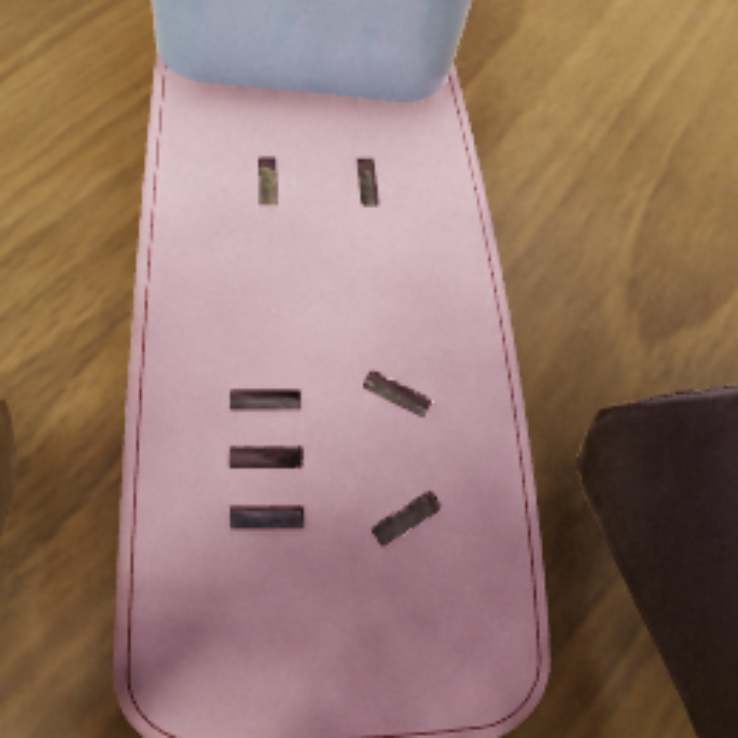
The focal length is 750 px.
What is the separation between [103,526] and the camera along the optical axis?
100 millimetres

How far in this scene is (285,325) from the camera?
83 millimetres

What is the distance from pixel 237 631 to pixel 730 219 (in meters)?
0.126

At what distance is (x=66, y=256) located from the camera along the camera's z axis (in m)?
0.114

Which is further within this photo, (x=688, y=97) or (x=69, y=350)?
(x=688, y=97)

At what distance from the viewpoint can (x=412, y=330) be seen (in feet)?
0.279

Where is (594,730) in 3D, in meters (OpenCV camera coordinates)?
(0.035, 0.054, 0.100)

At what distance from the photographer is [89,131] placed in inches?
4.90

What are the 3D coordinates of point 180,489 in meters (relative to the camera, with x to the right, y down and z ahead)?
(-0.019, 0.013, 0.074)

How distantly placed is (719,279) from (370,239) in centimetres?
8.3

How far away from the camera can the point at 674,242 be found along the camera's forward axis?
0.447 ft

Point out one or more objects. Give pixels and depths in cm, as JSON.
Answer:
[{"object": "pink power strip", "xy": [364, 395], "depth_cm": 8.1}]

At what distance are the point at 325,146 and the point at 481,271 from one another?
0.085 ft

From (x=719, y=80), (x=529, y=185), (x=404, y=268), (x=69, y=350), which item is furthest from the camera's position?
(x=719, y=80)

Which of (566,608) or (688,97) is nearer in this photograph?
(566,608)

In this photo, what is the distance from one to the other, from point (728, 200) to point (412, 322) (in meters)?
0.097

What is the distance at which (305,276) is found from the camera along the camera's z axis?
0.086 meters

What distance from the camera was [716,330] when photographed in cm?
13.0
